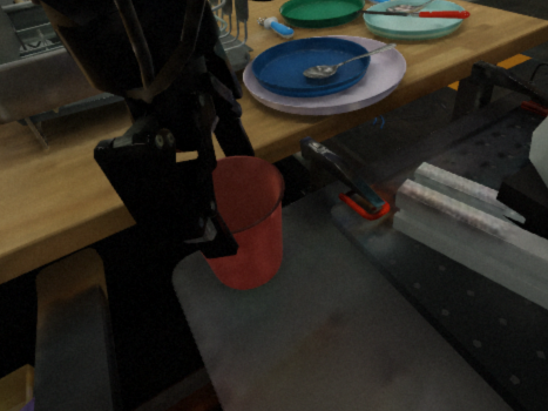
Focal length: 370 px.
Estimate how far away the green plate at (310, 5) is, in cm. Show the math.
Real span ≈ 16.9 cm
Edges: (279, 10), (356, 10)
Span in the image = 356 - 279 = 77 px
Distance from the camera = focal length * real span / span in the image = 370 * 16.9 / 77 = 81.2 cm
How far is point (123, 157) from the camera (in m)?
0.154
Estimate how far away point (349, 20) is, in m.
0.745
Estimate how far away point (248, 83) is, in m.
0.562
